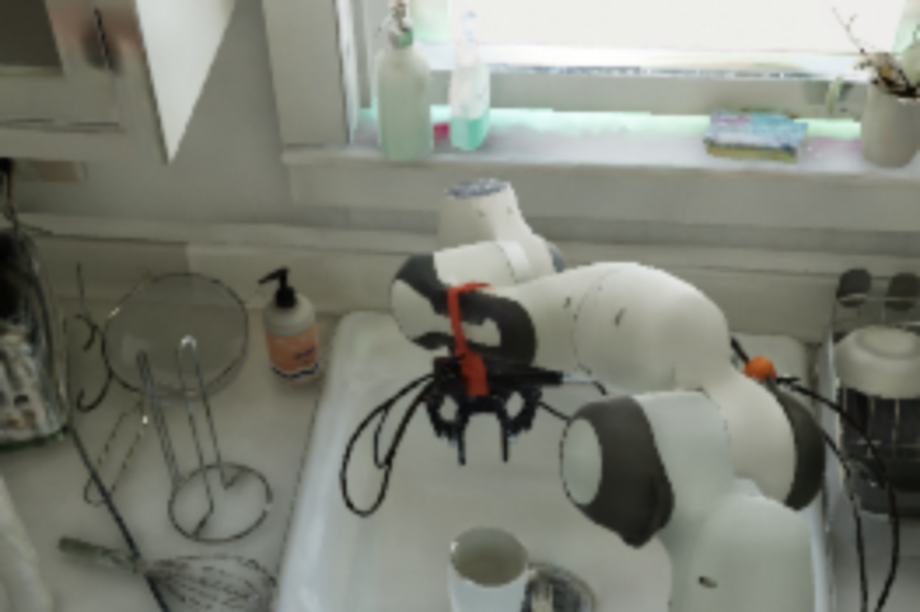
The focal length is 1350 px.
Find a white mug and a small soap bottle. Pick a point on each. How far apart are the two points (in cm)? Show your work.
White mug: pixel (477, 599), depth ~ 162.6 cm
Small soap bottle: pixel (470, 85), depth ~ 162.0 cm
Difference across the image ~ 61.8 cm
Depth difference = 162.6 - 162.0 = 0.6 cm
Straight-line distance = sqrt(difference across the image**2 + depth difference**2) = sqrt(61.8**2 + 0.6**2) = 61.8 cm
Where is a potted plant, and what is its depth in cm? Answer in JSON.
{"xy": [886, 134], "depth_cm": 157.8}
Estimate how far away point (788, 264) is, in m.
1.77
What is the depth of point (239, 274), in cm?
187.6
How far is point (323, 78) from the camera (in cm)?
163.2
